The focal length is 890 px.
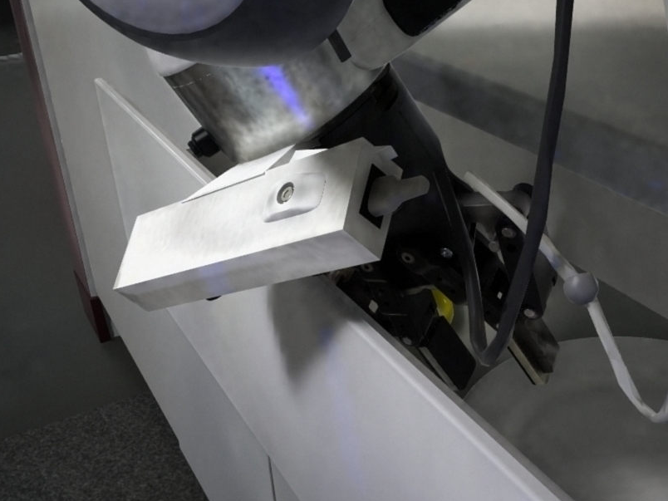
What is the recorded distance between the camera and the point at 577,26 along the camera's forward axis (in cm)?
45.3

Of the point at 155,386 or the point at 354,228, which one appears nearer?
the point at 354,228

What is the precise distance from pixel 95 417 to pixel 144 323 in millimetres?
388

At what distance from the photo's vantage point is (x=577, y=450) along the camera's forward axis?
1.469ft

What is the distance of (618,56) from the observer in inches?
15.67

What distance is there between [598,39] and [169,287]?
9.35 inches

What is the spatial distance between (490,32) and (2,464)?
55.63 inches

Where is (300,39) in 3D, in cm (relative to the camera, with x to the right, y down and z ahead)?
(-0.9, -5.4, 23.1)

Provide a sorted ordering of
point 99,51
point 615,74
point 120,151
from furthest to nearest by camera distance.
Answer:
point 99,51
point 120,151
point 615,74

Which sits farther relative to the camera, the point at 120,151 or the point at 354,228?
the point at 120,151

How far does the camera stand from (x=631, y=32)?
433 mm

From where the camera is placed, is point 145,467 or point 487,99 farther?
point 145,467

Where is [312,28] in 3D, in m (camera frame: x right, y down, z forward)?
(-0.005, -0.056, 0.227)

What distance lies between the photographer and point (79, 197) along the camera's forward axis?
1.72m

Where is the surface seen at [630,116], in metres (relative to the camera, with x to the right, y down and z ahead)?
(0.109, -0.049, 0.325)

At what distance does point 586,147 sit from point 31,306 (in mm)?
1969

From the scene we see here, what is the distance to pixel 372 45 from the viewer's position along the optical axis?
343 mm

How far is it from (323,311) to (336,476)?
0.289 feet

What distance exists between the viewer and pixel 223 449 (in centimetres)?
109.5

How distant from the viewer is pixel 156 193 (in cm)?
58.6

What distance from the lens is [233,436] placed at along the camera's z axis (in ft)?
3.36

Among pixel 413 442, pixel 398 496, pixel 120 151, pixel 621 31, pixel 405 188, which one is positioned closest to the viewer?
pixel 405 188

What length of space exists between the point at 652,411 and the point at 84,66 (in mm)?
1176
